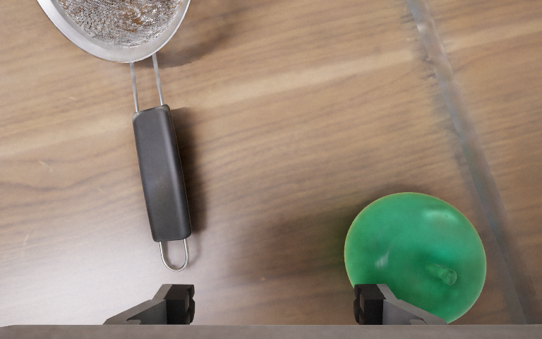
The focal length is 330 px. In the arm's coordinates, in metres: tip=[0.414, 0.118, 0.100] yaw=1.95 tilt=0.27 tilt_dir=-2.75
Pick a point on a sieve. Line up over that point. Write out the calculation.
Sieve: pixel (174, 219)
Where the gripper would land: (273, 273)
Error right in the image ≈ -0.065 m
Error up in the image ≈ 0.038 m
Image right, in the arm's axes = (cos(yaw), sin(yaw)) = (cos(1.95), sin(1.95)) = (-0.370, 0.929)
Image up, in the arm's axes = (-sin(yaw), cos(yaw)) = (-0.929, -0.370)
Move = error right × image right + error up × image up = -0.065 × (-0.370, 0.929) + 0.038 × (-0.929, -0.370) = (-0.011, -0.074) m
New position = tip + move = (0.414, 0.118) + (-0.011, -0.074) = (0.403, 0.044) m
Length of the move = √((-0.011)² + (-0.074)²) = 0.075 m
Lined up before the move (within 0.02 m)? 0.075 ≥ 0.02, so no
